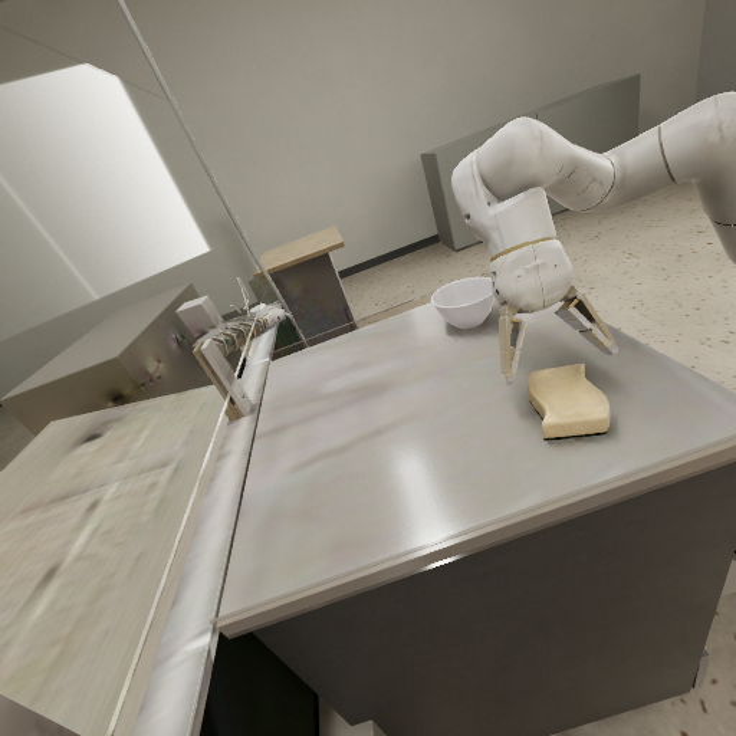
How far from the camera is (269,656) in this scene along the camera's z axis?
0.493 metres

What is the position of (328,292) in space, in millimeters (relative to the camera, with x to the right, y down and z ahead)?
(-162, -309, 1507)

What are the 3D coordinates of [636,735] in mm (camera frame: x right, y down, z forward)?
(553, 758, 761)

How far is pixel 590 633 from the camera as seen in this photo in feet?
1.827

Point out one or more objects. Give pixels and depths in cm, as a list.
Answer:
- white bowl (465,295): 78.2 cm
- yellow sponge (569,408): 44.1 cm

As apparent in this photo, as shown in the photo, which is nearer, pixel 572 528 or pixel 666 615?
pixel 572 528

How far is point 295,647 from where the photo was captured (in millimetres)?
463

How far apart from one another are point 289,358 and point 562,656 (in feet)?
2.486

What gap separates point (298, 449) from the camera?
595 millimetres

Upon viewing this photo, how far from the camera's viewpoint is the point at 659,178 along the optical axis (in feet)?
1.994

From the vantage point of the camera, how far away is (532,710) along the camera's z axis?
682 mm

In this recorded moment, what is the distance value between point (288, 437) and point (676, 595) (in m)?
0.629

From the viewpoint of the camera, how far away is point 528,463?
43.4 cm

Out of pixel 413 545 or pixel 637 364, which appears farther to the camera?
pixel 637 364

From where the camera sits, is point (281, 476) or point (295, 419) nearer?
point (281, 476)

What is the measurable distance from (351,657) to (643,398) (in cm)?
50.6

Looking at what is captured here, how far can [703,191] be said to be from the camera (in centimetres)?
63.6

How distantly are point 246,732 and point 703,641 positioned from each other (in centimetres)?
74.9
